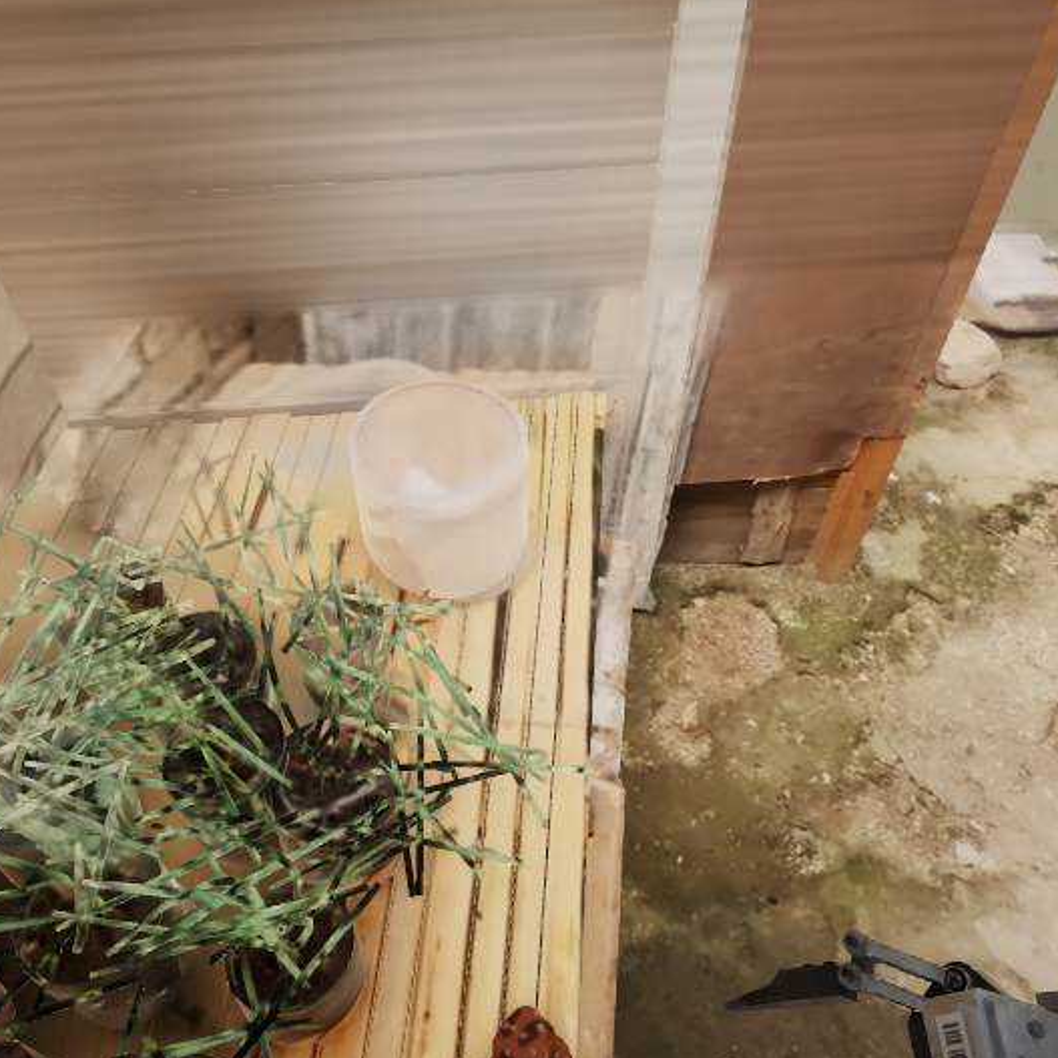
Query: Looking at the translucent jar, how wide is it? In cm, please.
Result: 13.7 cm
Query: Please report the distance between the lens and the translucent jar. In cm, please.
Result: 73.5 cm
